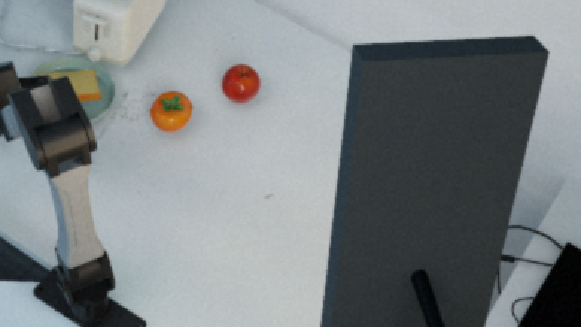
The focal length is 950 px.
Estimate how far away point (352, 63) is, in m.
0.876
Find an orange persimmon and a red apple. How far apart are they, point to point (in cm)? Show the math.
Orange persimmon: at (175, 118), depth ≈ 185.9 cm
Red apple: at (245, 79), depth ≈ 192.0 cm
Gap across the image ≈ 15.6 cm
Depth gap = 192.0 − 185.9 = 6.1 cm
Distance = √(gap across the image² + depth gap²) = √(15.6² + 6.1²) = 16.8 cm
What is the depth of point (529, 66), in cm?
88.4
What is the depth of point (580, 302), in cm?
175.9
